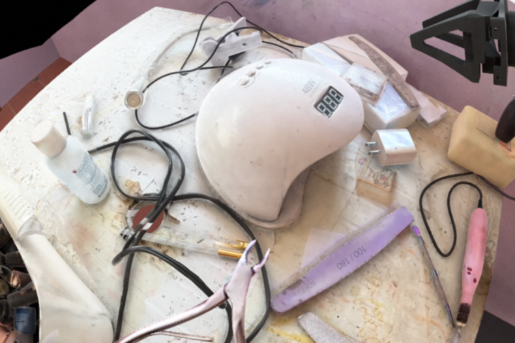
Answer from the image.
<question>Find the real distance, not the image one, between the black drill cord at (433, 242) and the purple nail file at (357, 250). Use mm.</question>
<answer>96mm</answer>
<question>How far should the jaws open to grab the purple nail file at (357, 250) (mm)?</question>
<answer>25mm</answer>
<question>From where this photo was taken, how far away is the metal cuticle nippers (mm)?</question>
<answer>106mm</answer>
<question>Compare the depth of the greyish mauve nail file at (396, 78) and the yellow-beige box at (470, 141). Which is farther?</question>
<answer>the greyish mauve nail file</answer>
